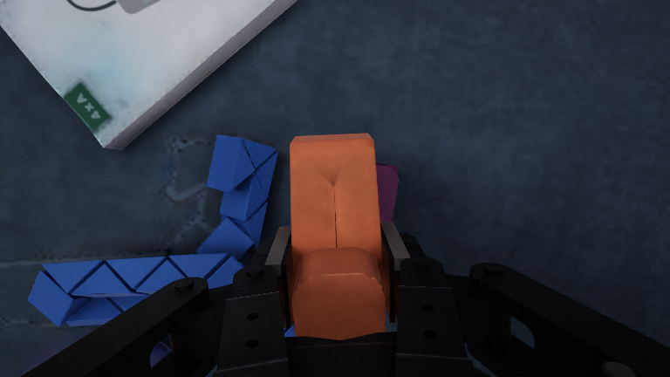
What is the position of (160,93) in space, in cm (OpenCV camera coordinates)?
(-11.0, -6.0, 24.7)

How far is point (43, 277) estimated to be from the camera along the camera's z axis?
20.9 cm

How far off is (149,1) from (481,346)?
0.263 m

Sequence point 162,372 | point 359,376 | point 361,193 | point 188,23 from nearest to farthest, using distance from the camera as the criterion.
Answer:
point 359,376 → point 162,372 → point 361,193 → point 188,23

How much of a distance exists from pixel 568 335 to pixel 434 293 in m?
0.027

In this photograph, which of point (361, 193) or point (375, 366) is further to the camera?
point (361, 193)

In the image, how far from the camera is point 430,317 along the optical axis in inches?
3.08

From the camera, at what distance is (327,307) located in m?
0.117

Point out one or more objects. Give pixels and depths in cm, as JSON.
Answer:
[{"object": "orange block", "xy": [324, 280], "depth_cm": 11.5}]

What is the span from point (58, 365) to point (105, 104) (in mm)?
213

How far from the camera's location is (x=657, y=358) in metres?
0.071

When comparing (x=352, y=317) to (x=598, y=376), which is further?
(x=352, y=317)

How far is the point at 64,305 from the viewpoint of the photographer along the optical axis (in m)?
0.213

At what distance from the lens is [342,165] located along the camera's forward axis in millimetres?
140

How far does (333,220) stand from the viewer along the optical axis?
0.135 m

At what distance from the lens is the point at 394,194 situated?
0.231m

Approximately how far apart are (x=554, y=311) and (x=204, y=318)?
85mm

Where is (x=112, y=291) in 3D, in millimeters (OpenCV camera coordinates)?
(-117, 55, 206)
